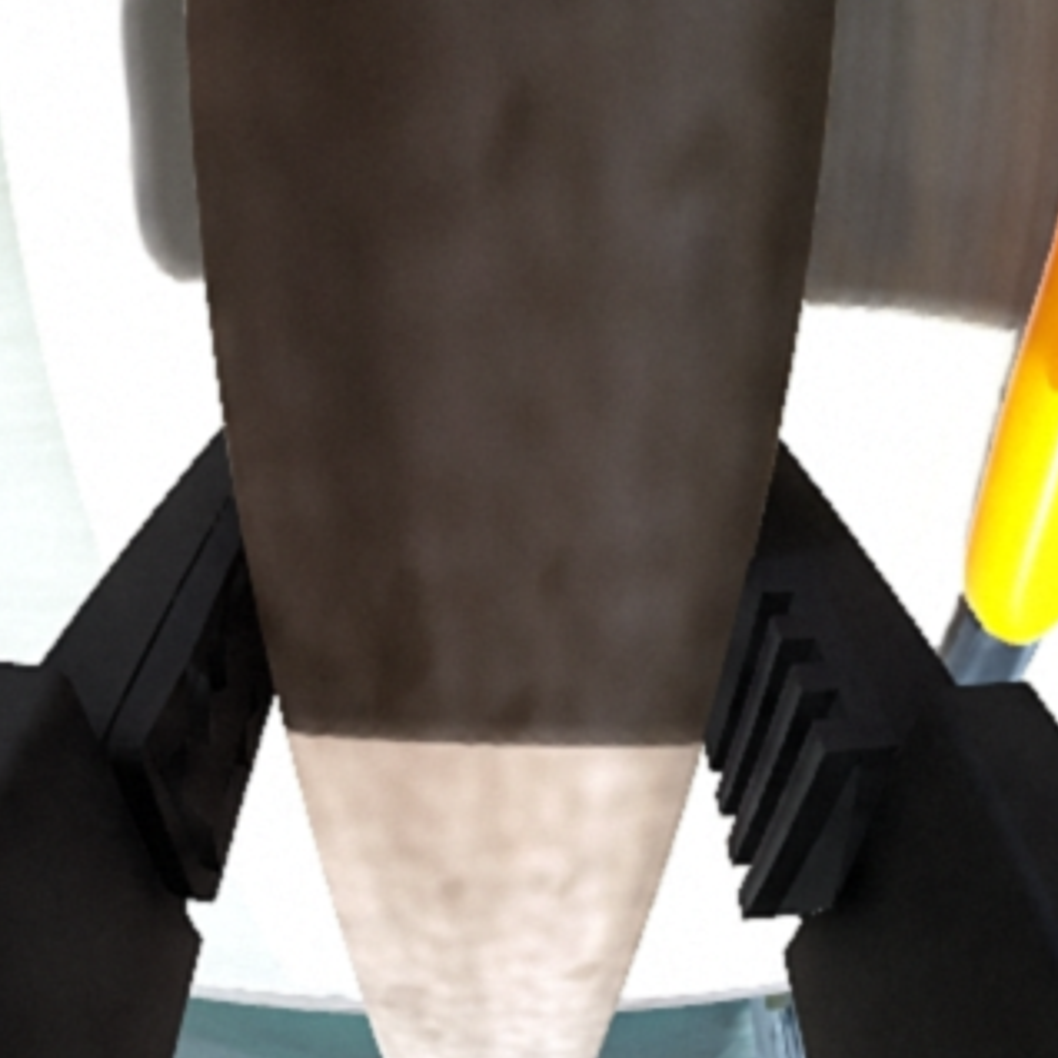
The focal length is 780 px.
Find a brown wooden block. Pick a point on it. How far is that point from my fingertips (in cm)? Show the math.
Where the fingertips would meet: pixel (500, 488), depth ~ 6.8 cm
Brown wooden block: pixel (480, 281), depth ~ 3.7 cm
Ahead = object depth - fingertip depth = 3.7 - 6.8 = -3.1 cm
Right of the fingertips ~ -0.1 cm
Down from the fingertips ~ -0.9 cm
Distance = sqrt(ahead**2 + right**2 + down**2) = sqrt((-3.1)**2 + (-0.1)**2 + (-0.9)**2) = 3.2 cm
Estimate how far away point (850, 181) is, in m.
0.09
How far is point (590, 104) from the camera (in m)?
0.03
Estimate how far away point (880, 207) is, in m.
0.09
